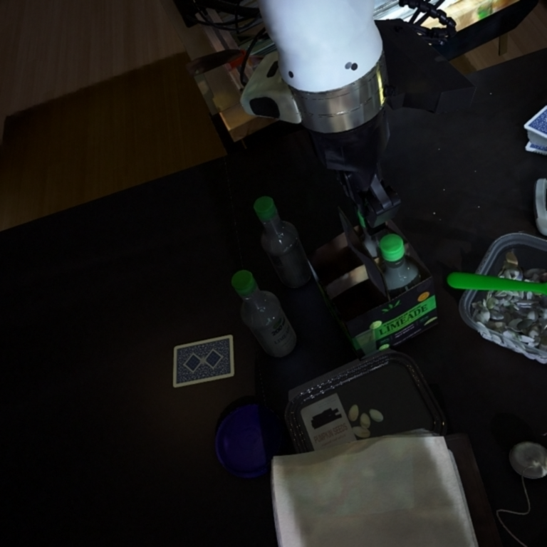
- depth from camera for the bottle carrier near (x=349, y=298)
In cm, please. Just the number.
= 80.7
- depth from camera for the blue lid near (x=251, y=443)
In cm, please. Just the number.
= 73.0
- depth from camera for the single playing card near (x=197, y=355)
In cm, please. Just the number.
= 82.6
